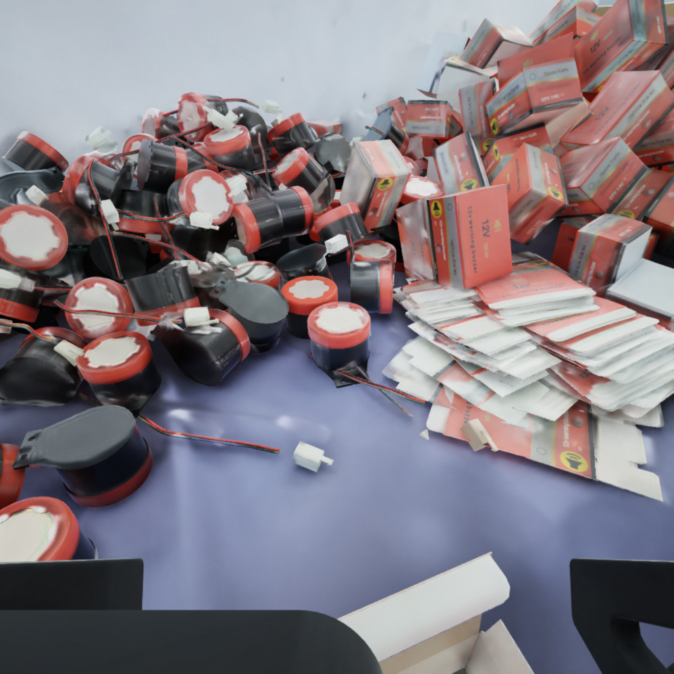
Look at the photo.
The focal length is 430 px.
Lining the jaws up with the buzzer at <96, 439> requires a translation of 15.1 cm to the left and 1.0 cm up.
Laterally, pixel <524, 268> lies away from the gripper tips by 17.4 cm to the right.
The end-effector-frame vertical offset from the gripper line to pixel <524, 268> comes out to 15.1 cm up.
